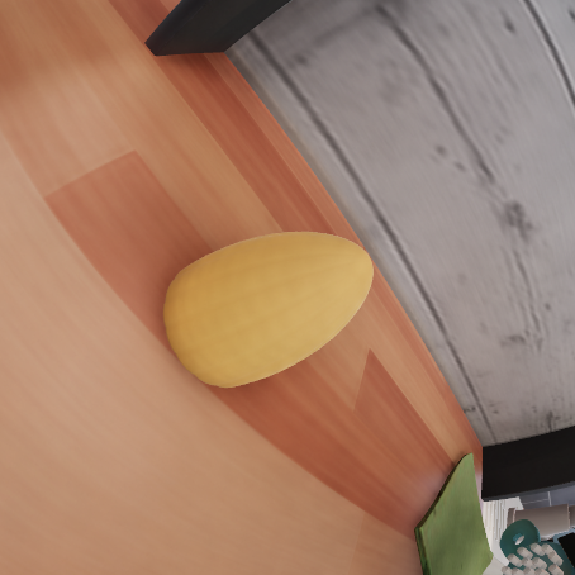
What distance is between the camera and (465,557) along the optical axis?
0.14 m

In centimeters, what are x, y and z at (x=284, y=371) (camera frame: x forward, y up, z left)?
(9.3, -2.4, 0.1)

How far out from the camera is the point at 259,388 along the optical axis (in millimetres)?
84

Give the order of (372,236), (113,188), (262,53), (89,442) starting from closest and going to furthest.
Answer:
(89,442), (113,188), (262,53), (372,236)

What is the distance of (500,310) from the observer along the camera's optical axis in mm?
155

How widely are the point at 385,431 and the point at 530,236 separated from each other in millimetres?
112

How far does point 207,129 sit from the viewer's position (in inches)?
4.03

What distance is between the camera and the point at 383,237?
158mm

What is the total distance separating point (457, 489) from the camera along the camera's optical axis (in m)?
0.15

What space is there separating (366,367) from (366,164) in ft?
0.29

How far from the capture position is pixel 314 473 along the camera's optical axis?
0.09 meters

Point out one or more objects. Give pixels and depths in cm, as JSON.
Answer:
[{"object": "yellow egg-shaped toy", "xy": [271, 281], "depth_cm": 5.6}, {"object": "blue brush", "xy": [532, 574], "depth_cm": 8.1}, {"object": "green cloth", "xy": [460, 543], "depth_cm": 13.6}]

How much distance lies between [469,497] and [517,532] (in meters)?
0.05

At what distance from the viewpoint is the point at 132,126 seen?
7.9 centimetres

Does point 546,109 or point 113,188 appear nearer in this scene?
point 113,188

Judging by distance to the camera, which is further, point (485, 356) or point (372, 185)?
point (485, 356)

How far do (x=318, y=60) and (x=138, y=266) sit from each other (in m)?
0.11

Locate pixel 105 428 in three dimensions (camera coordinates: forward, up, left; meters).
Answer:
(0.052, -0.026, 0.035)
